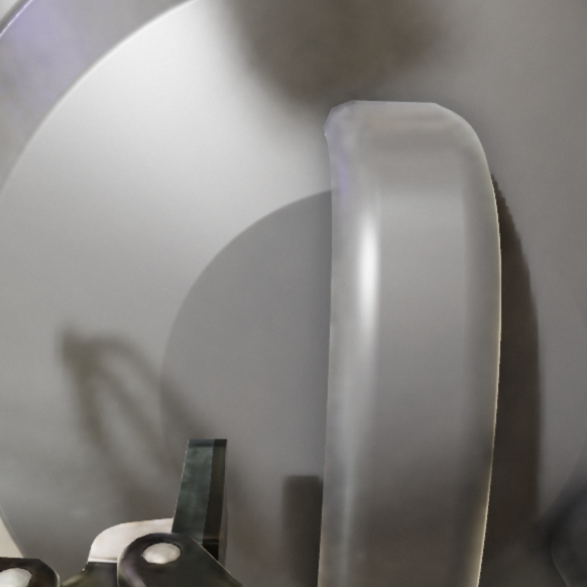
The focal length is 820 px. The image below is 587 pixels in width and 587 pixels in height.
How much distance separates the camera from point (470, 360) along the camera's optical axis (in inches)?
5.52

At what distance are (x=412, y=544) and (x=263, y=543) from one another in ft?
0.205

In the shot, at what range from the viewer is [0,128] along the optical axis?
19.1 cm

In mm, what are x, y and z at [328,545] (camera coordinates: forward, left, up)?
(149, -6, -45)

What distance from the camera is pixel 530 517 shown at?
7.87 inches

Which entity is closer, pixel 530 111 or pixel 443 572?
pixel 443 572

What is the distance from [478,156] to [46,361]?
4.29 inches

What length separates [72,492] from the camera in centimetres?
20.1

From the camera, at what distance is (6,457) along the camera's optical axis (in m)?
0.201

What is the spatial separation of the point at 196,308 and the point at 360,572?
0.224 ft

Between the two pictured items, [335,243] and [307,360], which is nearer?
[335,243]

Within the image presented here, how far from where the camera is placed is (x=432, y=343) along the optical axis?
0.140 meters

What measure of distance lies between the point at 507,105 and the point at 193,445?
100 mm

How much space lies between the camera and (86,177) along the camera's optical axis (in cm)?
18.4

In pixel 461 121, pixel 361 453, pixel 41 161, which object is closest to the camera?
pixel 361 453

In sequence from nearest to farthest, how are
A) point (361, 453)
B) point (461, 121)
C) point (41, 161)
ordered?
point (361, 453), point (461, 121), point (41, 161)

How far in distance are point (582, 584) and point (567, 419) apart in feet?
0.118

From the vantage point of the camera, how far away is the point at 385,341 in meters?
0.139

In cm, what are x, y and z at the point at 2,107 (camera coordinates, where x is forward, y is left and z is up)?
(19.3, 6.9, 4.4)

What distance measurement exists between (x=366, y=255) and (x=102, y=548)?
63 millimetres

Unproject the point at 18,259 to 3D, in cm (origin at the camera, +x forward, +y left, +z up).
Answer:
(18.9, 6.4, 0.8)

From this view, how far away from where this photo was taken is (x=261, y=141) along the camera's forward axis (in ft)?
0.588

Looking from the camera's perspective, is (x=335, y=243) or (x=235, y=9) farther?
(x=235, y=9)
